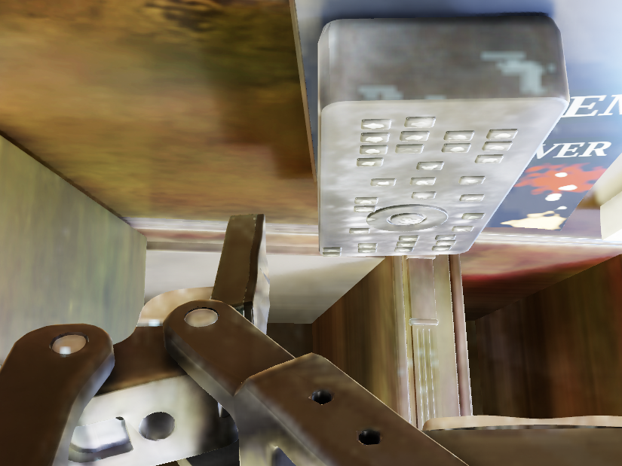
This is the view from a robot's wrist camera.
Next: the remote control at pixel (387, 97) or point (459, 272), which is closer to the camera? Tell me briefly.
Going with the remote control at pixel (387, 97).
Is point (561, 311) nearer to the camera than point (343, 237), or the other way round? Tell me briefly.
point (343, 237)
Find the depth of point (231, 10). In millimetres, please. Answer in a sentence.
The depth is 235 millimeters.
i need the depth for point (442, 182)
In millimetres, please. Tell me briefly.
Depth: 225 millimeters.
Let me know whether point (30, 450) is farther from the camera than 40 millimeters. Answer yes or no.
yes
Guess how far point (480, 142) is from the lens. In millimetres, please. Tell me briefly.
197 millimeters or so.
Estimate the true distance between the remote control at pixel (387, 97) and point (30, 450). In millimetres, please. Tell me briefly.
Looks like 113 millimeters.
